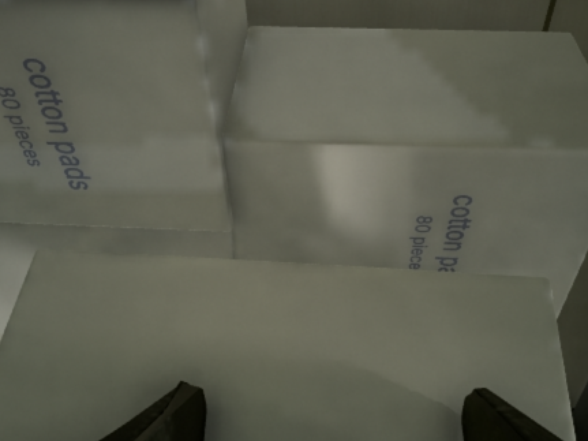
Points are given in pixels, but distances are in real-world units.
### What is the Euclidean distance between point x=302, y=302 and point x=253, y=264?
0.7 inches

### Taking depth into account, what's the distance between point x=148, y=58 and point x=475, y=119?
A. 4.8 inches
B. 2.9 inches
A

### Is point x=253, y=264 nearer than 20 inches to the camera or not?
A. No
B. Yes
B

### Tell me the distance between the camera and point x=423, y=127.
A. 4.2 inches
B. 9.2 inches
B

